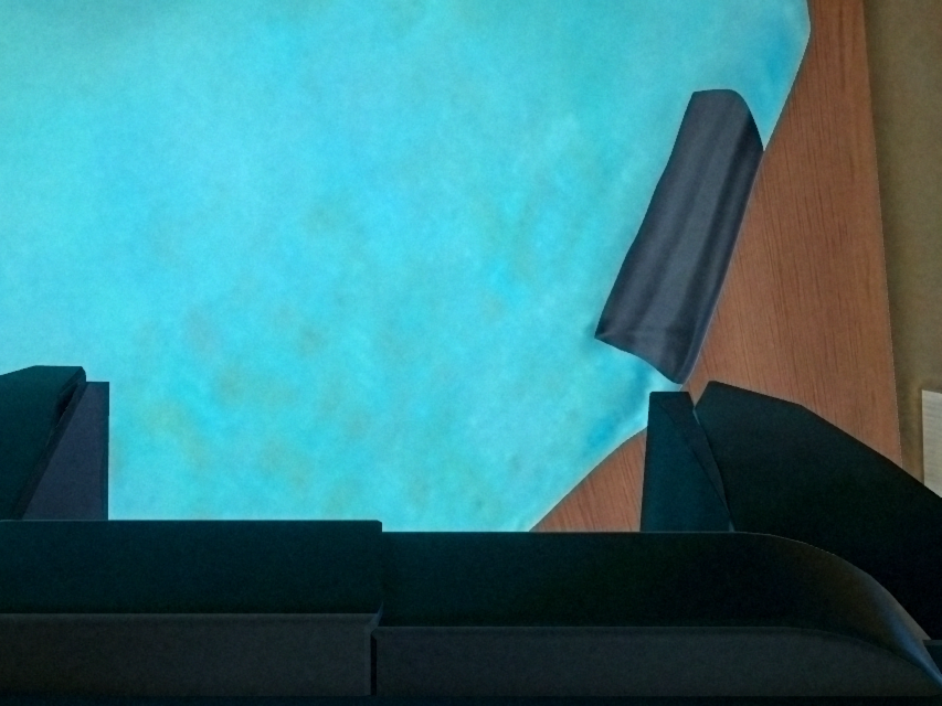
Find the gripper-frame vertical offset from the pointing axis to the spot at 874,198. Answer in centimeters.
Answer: 3.6cm down
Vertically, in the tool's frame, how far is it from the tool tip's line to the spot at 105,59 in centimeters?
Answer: 1.7cm up
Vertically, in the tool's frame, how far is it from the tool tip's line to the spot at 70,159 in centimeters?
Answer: 0.6cm up
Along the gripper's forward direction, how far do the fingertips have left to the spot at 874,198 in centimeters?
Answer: 16.7cm
